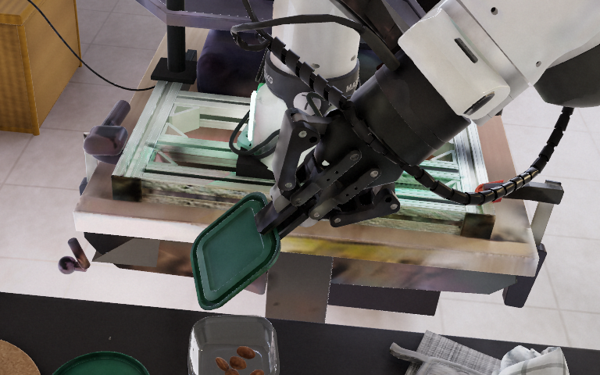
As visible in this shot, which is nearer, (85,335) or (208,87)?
(85,335)

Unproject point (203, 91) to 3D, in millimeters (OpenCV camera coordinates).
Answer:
(-152, -151, 1205)

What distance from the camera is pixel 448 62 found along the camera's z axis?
47.4cm

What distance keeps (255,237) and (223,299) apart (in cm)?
5.6

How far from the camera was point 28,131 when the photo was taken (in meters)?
2.42

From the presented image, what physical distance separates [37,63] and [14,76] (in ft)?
0.29

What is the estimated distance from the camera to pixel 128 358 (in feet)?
2.13

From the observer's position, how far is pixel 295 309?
1088 mm

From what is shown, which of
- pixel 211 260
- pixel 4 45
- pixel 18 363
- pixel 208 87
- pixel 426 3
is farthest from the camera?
pixel 4 45

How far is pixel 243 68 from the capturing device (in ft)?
3.87

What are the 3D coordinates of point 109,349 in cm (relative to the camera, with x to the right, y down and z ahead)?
(-20.0, 17.0, 80.0)

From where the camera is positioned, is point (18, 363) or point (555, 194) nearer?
point (18, 363)

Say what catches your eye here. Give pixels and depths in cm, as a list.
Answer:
- green lid (248, 252): 61.3 cm

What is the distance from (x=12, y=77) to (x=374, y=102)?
201.5cm

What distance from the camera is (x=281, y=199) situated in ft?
1.94

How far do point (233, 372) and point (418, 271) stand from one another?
351mm

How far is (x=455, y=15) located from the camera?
1.705 ft

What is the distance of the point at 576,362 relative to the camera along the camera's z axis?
83.8 centimetres
